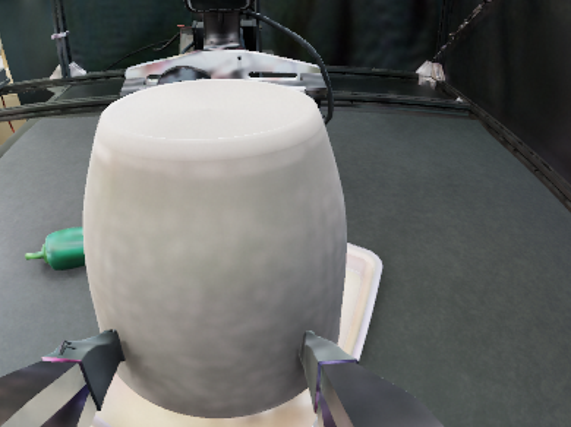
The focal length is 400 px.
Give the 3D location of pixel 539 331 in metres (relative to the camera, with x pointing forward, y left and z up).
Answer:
(0.255, -0.198, -0.087)

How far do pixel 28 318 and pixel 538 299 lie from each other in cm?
39.8

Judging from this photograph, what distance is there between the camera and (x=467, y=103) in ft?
2.055

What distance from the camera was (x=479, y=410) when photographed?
0.671 ft

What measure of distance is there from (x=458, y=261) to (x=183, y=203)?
27.7 centimetres

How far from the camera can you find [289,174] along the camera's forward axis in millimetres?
119

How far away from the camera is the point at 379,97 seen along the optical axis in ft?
1.962

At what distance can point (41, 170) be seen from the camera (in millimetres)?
404

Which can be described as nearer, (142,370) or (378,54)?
(142,370)

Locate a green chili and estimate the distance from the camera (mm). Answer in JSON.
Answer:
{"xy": [66, 246], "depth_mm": 266}

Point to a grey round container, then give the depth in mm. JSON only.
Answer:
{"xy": [255, 228], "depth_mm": 116}

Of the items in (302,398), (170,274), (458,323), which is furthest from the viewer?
(458,323)

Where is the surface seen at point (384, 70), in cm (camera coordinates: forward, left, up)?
(74.4, -20.1, 28.2)

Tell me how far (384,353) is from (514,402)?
0.096 m

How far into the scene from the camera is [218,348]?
12.8 centimetres

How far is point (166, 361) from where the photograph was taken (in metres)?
0.132

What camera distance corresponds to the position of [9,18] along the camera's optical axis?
0.661 metres

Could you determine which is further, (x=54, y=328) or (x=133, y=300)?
(x=54, y=328)

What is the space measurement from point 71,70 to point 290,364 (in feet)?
2.462
